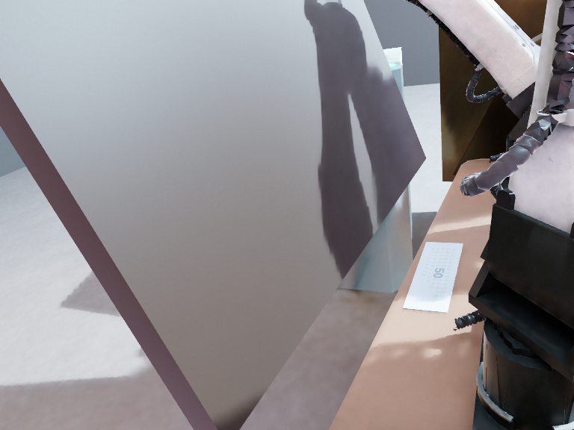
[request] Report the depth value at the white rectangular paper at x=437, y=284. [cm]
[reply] Looking through the camera, the white rectangular paper at x=437, y=284 is about 44.4 centimetres away.
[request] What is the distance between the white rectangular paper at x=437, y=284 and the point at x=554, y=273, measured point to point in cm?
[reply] Taking depth into account, the white rectangular paper at x=437, y=284 and the point at x=554, y=273 are 21.5 centimetres apart.
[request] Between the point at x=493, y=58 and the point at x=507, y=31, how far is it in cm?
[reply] In the real scene, the point at x=507, y=31 and the point at x=493, y=58 are separated by 3.4 centimetres, point to point.
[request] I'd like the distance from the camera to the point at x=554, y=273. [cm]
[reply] The camera is separated from the point at x=554, y=273 by 23.3 centimetres.
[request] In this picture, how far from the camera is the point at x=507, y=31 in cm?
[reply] The estimated depth of the point at x=507, y=31 from the camera is 52.9 centimetres.
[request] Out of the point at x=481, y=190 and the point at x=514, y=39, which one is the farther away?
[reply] Looking at the point at x=481, y=190 and the point at x=514, y=39, the one further back is the point at x=514, y=39.
